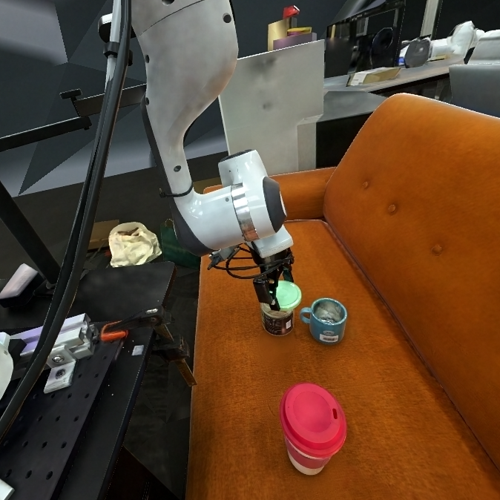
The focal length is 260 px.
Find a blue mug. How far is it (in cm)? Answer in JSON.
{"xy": [328, 313], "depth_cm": 69.2}
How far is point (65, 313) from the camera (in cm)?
11.9
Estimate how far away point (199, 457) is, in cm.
53.8
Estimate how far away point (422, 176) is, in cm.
67.2
